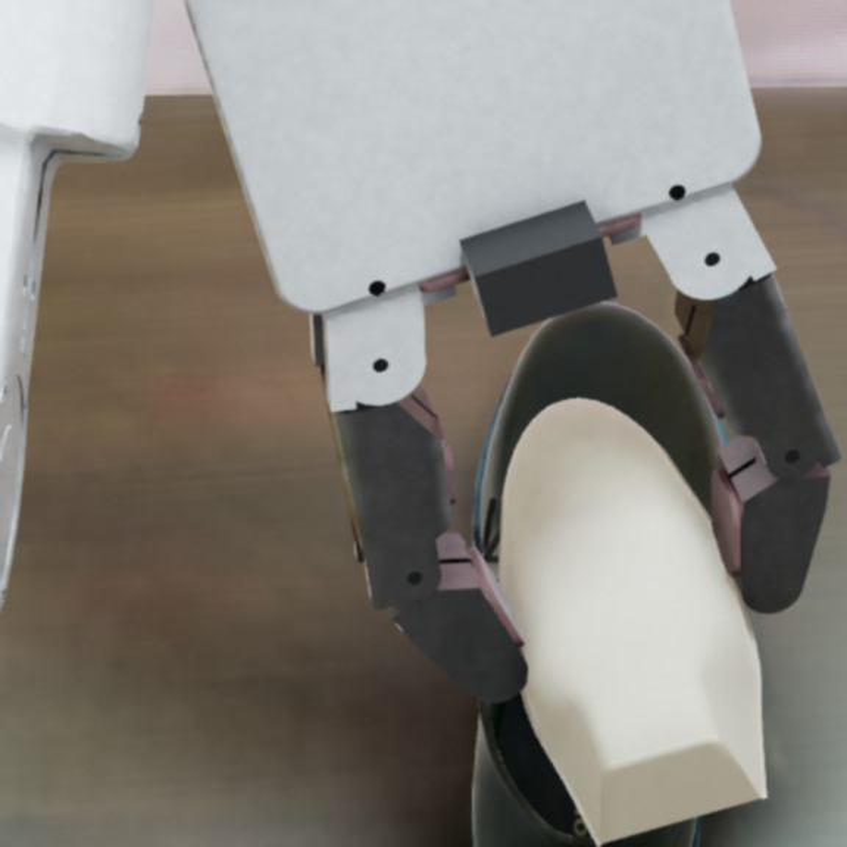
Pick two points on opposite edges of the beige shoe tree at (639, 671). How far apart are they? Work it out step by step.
Actual size ≈ 14.7 cm
Endpoints: (561, 401), (682, 820)
Apparent size = √((682 − 561)² + (820 − 401)²) = 436 px
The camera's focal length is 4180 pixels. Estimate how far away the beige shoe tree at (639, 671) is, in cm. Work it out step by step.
Depth = focal length × actual size ÷ apparent size = 4180 × 14.7 ÷ 436 = 140.9 cm
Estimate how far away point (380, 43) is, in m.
1.223
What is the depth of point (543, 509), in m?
1.368
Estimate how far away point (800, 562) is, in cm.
135.8
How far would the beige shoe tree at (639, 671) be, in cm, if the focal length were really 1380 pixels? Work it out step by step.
Depth = focal length × actual size ÷ apparent size = 1380 × 14.7 ÷ 436 = 46.5 cm
